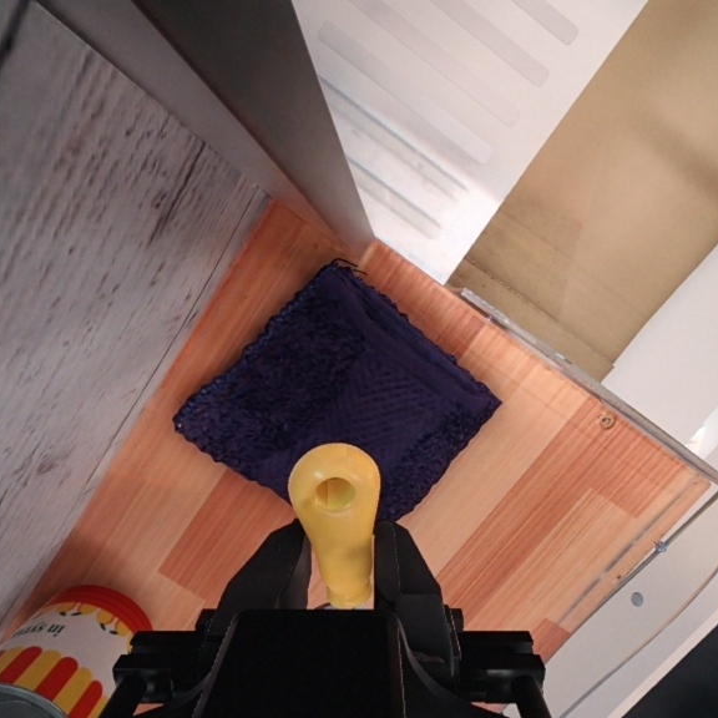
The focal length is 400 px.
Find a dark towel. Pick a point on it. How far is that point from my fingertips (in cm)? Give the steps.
Where the fingertips would meet: at (342, 548), depth ≈ 13.7 cm
Dark towel: at (323, 338), depth ≈ 16.5 cm
Ahead = object depth - fingertip depth = 16.5 - 13.7 = 2.8 cm
Right of the fingertips ≈ -1.0 cm
Down from the fingertips ≈ -7.4 cm
Distance = √(ahead² + right² + down²) = √(2.8² + (-1.0)² + (-7.4)²) = 8.0 cm
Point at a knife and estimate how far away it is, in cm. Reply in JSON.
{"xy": [340, 535], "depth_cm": 11.8}
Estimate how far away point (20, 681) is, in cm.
15.7
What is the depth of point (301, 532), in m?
0.12
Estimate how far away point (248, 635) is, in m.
0.06
